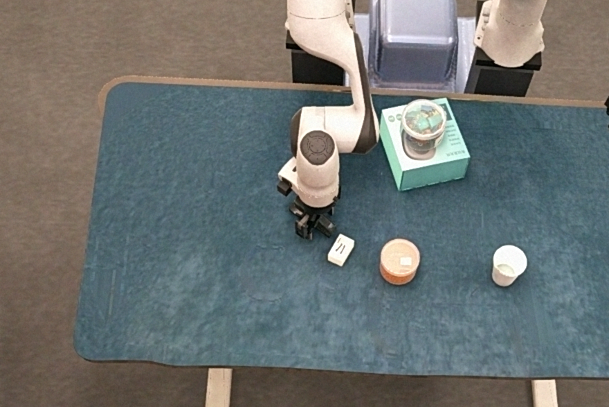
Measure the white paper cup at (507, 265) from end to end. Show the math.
True span ≈ 7.1 cm
Edges: (494, 253), (517, 275)
Apparent span = sqrt((517 - 494)^2 + (275 - 253)^2) = 32 px
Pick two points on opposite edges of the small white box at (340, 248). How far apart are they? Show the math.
True span ≈ 6.6 cm
Edges: (333, 262), (348, 237)
Apparent span = sqrt((348 - 333)^2 + (262 - 237)^2) = 29 px
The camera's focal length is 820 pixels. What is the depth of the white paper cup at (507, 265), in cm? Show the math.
Depth = focal length * true span / apparent span = 820 * 7.1 / 32 = 181.9 cm
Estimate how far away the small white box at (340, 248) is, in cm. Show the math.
Depth = focal length * true span / apparent span = 820 * 6.6 / 29 = 186.6 cm
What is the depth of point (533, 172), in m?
2.007
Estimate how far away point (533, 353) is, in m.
1.799
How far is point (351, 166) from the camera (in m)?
1.992
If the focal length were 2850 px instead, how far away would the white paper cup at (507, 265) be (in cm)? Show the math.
Depth = focal length * true span / apparent span = 2850 * 7.1 / 32 = 632.3 cm
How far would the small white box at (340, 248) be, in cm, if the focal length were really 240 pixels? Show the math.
Depth = focal length * true span / apparent span = 240 * 6.6 / 29 = 54.6 cm
